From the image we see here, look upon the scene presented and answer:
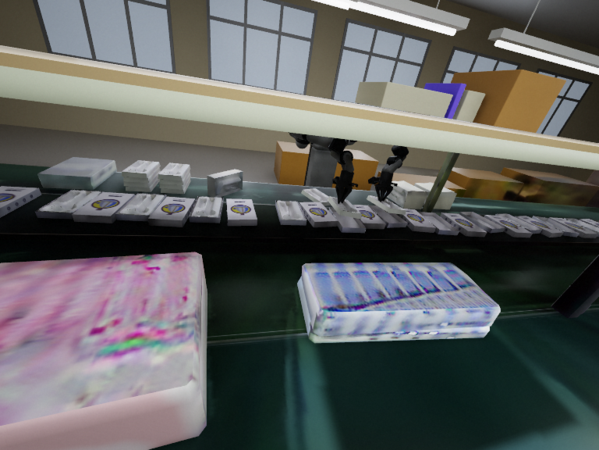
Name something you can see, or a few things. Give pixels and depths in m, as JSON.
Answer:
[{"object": "white moulded tray", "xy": [346, 206], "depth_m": 1.060}, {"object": "conveyor belt", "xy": [268, 229], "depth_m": 0.926}, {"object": "brown carton", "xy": [524, 98], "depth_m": 0.795}, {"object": "white printed box", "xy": [242, 210], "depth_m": 0.969}]

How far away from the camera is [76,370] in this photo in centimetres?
32.1

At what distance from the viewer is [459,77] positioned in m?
0.96

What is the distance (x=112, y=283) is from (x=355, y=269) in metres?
0.55

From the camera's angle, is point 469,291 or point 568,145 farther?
point 469,291

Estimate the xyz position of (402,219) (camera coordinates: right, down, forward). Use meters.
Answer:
(0.492, -0.024, 1.137)

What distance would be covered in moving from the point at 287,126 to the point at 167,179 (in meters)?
0.96

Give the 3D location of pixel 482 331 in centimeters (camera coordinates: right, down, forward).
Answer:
(47.4, 27.6, 62.0)

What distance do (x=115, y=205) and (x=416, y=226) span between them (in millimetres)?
1218

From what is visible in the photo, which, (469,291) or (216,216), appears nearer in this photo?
(469,291)

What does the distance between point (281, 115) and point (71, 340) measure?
44.4 centimetres

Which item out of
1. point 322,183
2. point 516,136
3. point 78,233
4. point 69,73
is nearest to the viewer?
point 69,73

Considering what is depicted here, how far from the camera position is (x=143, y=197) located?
96.6cm

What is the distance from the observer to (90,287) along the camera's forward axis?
44.3 centimetres

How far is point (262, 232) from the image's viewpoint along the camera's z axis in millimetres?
900

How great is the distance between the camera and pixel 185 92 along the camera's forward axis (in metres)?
0.27

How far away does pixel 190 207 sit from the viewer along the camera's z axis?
93.6cm

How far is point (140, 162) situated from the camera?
1159mm
